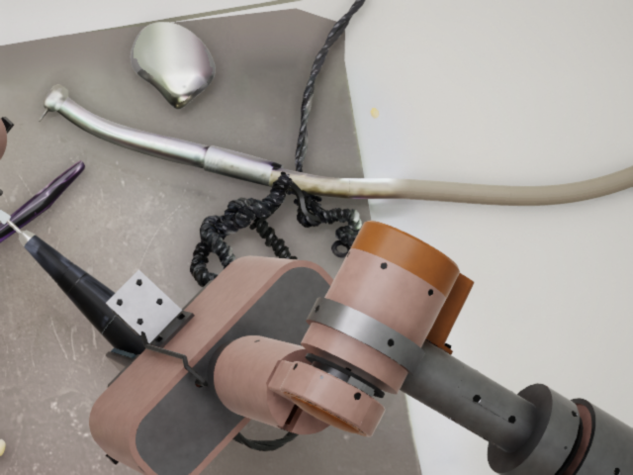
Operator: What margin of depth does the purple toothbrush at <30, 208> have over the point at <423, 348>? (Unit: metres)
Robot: About 0.35 meters.
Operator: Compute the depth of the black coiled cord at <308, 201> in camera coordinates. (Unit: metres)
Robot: About 1.53 meters.
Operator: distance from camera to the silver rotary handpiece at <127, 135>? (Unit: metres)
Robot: About 1.54 meters.
